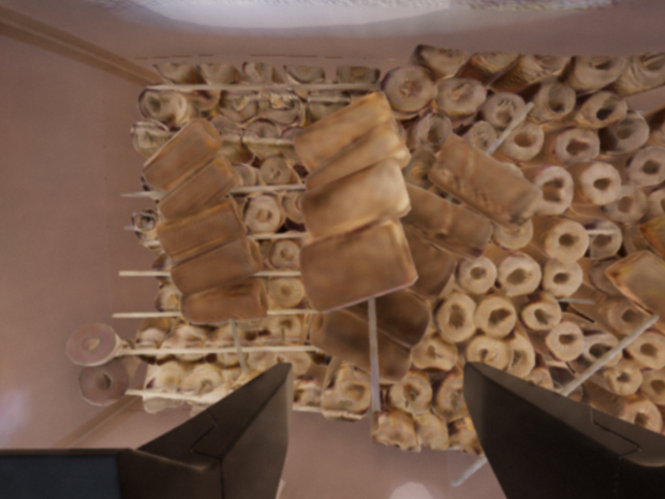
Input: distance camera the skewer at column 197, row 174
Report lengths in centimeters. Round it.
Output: 18
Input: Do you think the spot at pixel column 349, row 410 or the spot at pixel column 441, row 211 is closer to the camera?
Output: spot at pixel column 441, row 211
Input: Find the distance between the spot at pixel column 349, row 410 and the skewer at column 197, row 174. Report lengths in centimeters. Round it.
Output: 13
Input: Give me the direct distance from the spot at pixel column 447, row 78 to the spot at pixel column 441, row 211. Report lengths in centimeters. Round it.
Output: 6
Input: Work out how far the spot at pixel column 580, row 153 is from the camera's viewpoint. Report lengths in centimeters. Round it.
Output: 17
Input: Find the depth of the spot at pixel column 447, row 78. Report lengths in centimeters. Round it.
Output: 16
